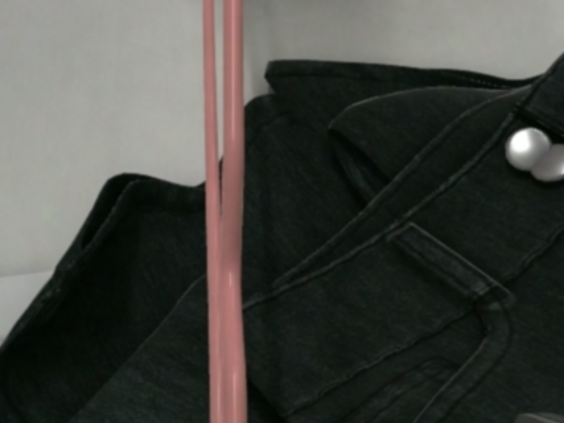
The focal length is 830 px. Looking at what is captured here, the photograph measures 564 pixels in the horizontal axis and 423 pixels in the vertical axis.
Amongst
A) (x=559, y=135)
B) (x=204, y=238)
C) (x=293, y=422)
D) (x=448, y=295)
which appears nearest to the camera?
(x=293, y=422)

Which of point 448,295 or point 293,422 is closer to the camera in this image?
point 293,422

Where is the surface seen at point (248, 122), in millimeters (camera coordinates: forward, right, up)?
(415, -17, 44)

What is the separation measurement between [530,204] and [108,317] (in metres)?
0.18

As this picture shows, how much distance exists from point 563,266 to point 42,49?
0.31 meters

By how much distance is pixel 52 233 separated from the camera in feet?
1.30

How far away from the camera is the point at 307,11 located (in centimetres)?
46.6

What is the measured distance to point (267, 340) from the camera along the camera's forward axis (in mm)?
319

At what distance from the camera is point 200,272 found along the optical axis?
36.9cm

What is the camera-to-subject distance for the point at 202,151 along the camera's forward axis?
0.42m

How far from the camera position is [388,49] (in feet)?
1.46

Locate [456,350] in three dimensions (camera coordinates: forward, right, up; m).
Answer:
(0.290, 0.060, -0.049)

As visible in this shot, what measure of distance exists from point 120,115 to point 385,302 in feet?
0.62

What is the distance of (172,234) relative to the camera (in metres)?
0.37

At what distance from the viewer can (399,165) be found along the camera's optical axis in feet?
1.21

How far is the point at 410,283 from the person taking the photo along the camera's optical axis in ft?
1.07

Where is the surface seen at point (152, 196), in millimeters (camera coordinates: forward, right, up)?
(369, -58, 7)

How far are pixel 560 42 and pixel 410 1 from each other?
0.08 metres

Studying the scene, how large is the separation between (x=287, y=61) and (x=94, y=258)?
0.526ft

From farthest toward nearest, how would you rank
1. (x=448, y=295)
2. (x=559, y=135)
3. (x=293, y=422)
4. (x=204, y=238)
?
(x=204, y=238)
(x=559, y=135)
(x=448, y=295)
(x=293, y=422)

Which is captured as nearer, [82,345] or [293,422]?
[293,422]

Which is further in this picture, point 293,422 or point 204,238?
point 204,238

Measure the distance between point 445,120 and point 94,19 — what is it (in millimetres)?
220
